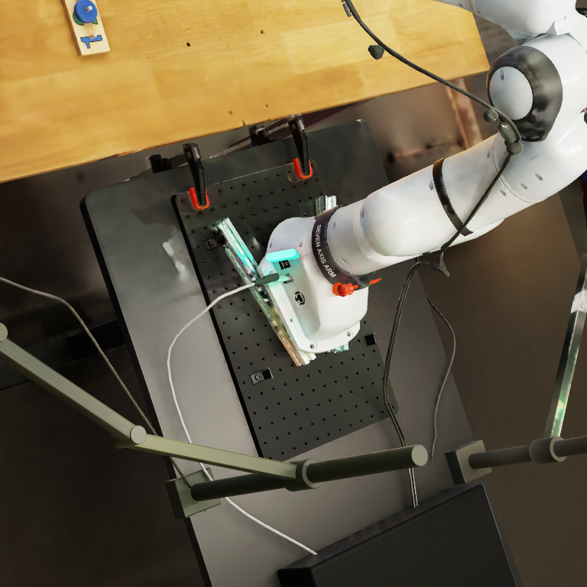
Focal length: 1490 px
- Work out how far point x=320, y=323 is from the camera's viewpoint.
1) 3.66 m
2) 2.36 m
- 2
- Work out how far point x=361, y=299 is from the camera's viewpoint.
1) 2.38 m
2) 5.11 m
3) 1.11 m
- 1
- Work out how far point x=215, y=78 is from the camera's viewpoint.
1) 0.55 m
2) 5.29 m
3) 2.48 m
4) 1.17 m
- 3
- Work out how far point x=162, y=364 is from the camera's viewpoint.
1) 1.11 m
2) 2.31 m
- 2
- Work out how far point x=399, y=311 is from the camera's viewpoint.
1) 4.06 m
2) 12.40 m
3) 2.33 m
4) 7.10 m
- 3
- Work out how far point x=85, y=215 is from the camera's viewpoint.
1) 9.49 m
2) 4.66 m
3) 2.29 m
- 3
